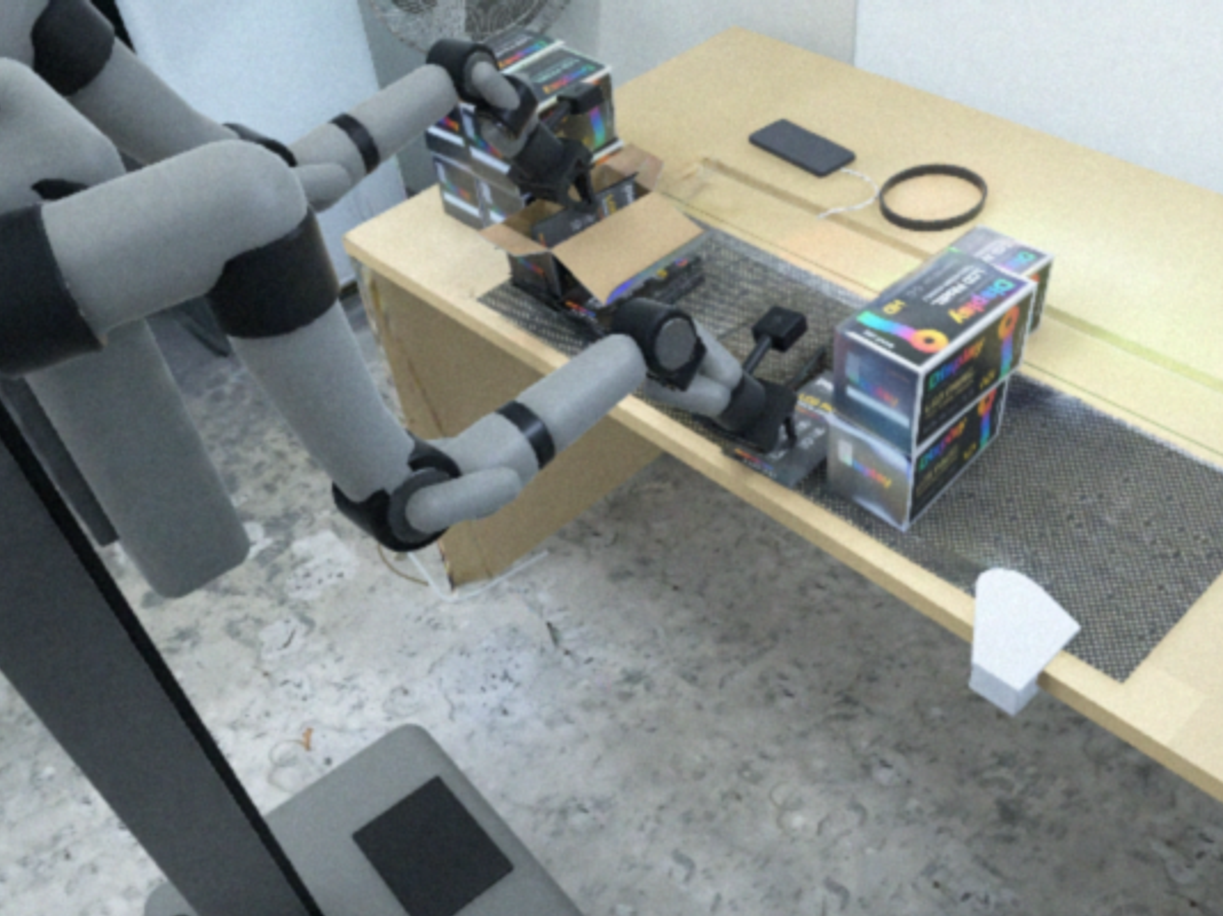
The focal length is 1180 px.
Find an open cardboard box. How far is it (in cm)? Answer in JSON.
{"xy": [633, 250], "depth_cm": 143.8}
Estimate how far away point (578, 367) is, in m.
1.025
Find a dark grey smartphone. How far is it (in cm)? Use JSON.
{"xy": [823, 159], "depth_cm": 168.7}
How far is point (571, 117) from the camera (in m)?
1.507
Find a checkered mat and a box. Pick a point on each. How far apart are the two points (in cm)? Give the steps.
Checkered mat: at (1079, 507), depth ≈ 120.5 cm
Box: at (908, 374), depth ≈ 106.9 cm
Difference in the image plane ≈ 23.6 cm
Depth difference = 120.5 - 106.9 = 13.6 cm
Straight-line distance = √(difference in the image plane² + depth difference²) = √(23.6² + 13.6²) = 27.2 cm
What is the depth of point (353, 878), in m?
1.646
